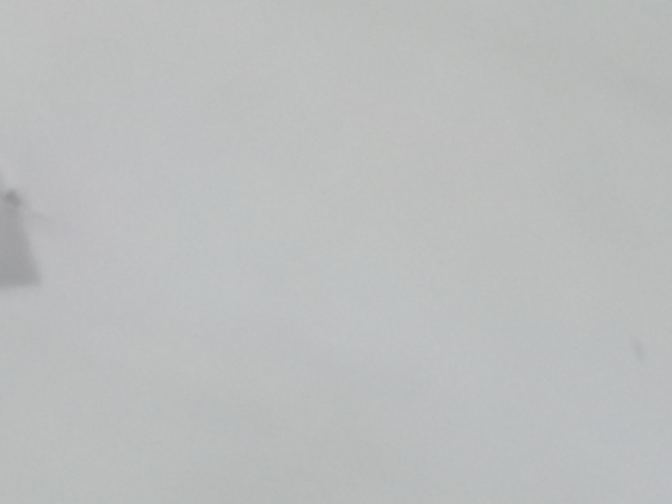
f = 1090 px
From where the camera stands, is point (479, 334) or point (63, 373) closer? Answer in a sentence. I'd say point (63, 373).
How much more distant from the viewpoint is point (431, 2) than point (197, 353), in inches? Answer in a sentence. It's 10.0 in farther away.
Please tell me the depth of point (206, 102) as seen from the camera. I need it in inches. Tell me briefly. 21.9 in or so.
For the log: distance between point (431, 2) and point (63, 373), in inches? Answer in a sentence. I get 15.4 in.
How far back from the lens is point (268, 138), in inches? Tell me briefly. Around 22.0 in.
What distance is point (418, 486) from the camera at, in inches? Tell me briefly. Looks like 18.0 in.
